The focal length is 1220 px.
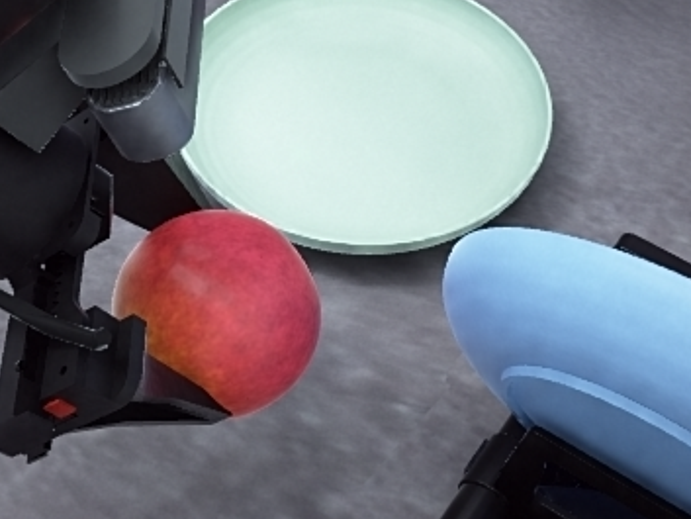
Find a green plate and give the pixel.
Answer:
(325,134)

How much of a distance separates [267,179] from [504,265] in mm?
257

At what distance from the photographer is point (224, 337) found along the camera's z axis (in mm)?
421

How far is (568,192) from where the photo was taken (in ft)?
2.114

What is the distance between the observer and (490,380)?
0.465 m

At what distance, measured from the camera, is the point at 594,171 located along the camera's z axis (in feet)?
2.147

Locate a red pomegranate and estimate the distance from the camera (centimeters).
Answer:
(224, 273), 42.4 centimeters

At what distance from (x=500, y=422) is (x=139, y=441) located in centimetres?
16.2

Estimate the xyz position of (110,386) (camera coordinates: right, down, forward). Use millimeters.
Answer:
(-71, 38, 365)

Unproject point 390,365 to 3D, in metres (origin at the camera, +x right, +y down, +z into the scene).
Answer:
(0.021, 0.049, 0.574)

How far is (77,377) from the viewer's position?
357mm

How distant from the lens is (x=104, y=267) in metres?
0.599

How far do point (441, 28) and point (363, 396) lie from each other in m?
0.241

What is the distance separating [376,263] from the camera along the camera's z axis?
610mm

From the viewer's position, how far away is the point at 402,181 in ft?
2.083

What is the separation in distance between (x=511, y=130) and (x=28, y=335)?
347 millimetres
